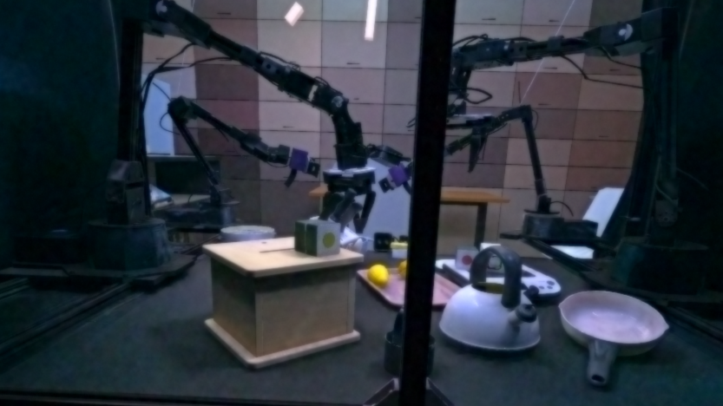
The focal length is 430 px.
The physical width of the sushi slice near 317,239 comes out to 4 cm.
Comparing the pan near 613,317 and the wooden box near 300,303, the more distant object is the pan.
